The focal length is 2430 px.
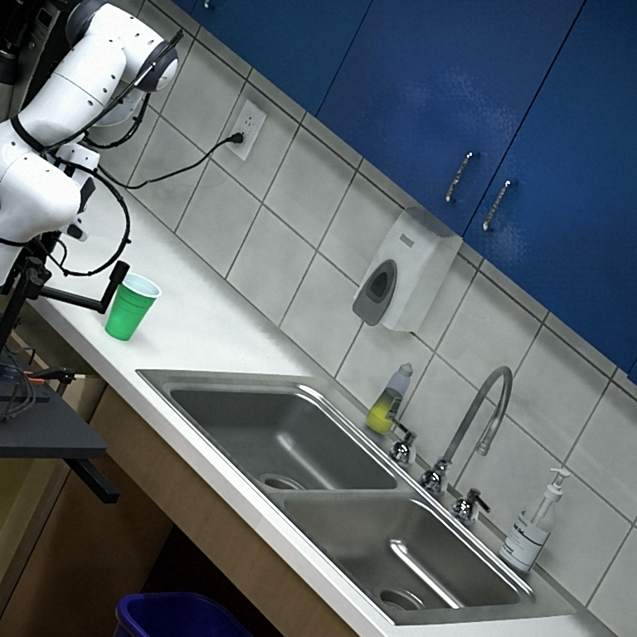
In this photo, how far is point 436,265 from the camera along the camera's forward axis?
16.358 feet

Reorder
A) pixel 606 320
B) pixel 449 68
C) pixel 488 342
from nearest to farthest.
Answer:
pixel 606 320 < pixel 449 68 < pixel 488 342

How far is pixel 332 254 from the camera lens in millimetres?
5243

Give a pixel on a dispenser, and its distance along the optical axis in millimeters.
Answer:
(381, 294), 4997 millimeters

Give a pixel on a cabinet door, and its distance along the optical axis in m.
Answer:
[403,76], 4.638 m

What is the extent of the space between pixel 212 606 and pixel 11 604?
454 mm

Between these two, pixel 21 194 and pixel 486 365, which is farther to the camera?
pixel 486 365

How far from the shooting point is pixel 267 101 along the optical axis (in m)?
5.397

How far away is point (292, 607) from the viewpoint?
446.0cm

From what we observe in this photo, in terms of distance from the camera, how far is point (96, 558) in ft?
16.840

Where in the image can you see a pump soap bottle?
(526, 547)

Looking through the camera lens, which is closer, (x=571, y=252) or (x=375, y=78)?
(x=571, y=252)

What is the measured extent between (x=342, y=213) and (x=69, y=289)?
630mm

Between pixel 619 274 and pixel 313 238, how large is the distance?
1148 millimetres

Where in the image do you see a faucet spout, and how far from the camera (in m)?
[456,442], 4.877 m

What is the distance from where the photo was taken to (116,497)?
14.316ft

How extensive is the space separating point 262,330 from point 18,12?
3.033 ft

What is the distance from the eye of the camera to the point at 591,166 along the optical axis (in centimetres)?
432.5

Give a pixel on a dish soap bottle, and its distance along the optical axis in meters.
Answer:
(377, 420), 5.045 meters

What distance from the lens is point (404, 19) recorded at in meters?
4.644

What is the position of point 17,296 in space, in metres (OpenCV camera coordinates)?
(-0.509, -0.037, 4.111)

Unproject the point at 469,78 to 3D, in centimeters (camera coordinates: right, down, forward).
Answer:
(28.1, -44.8, 452.8)

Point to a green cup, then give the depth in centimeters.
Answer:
(133, 302), 485.0 centimeters
